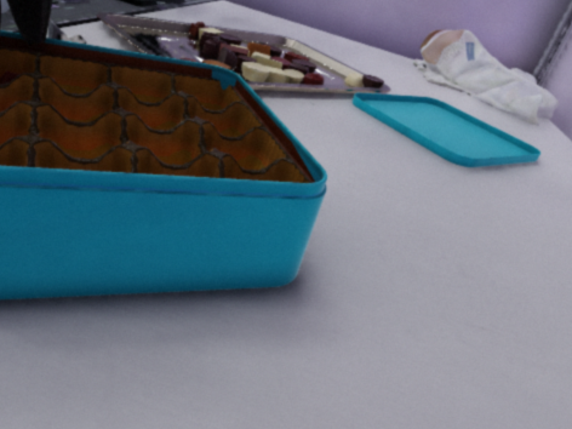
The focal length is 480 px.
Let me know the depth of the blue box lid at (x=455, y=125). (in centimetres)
about 64.8 cm
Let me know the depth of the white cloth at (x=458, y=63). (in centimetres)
about 93.5 cm
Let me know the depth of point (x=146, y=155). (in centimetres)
about 23.4 cm
